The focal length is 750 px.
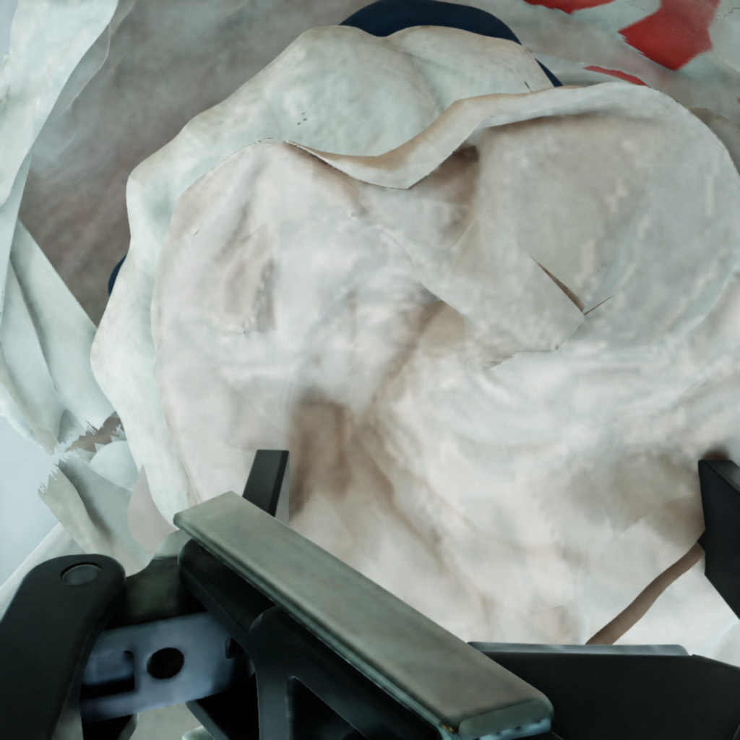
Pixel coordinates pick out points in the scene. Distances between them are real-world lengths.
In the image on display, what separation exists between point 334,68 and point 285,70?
13 mm

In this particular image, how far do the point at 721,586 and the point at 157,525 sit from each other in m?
0.145

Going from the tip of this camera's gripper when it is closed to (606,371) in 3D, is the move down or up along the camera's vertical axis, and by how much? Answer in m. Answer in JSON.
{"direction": "up", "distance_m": 0.023}

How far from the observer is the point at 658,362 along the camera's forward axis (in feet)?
0.457

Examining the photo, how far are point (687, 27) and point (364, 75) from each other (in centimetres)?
13.0

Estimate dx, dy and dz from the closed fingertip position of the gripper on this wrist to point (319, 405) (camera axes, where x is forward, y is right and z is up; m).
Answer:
(0.012, -0.038, 0.015)

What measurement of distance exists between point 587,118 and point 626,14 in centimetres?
17.6

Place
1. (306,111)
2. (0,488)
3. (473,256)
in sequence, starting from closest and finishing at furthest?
(473,256) → (306,111) → (0,488)

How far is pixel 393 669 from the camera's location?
0.251 ft

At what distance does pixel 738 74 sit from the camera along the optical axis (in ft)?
0.824

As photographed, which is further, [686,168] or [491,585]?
[491,585]

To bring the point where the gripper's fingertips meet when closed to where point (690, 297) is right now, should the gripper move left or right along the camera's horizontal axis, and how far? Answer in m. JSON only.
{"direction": "right", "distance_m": 0.024}

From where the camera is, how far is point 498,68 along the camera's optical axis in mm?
188

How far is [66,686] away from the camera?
0.276 ft

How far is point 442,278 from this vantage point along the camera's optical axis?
144 mm

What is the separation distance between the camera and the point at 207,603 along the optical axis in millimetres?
103

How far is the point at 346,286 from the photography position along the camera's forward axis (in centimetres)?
15.8

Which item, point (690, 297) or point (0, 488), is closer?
point (690, 297)

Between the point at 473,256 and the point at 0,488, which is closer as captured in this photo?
the point at 473,256

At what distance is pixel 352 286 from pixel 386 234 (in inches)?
0.89

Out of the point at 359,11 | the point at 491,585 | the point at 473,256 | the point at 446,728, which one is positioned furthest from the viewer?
the point at 359,11

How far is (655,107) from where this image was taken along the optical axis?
0.345 feet

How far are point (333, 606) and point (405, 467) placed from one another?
8.3 centimetres

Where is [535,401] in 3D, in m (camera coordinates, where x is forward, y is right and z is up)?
(0.143, 0.032, -0.006)

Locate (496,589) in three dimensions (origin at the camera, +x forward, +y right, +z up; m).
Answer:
(0.156, 0.027, -0.046)

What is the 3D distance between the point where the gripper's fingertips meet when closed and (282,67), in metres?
0.112

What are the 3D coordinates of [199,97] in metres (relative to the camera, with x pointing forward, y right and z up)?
(0.269, -0.061, 0.099)
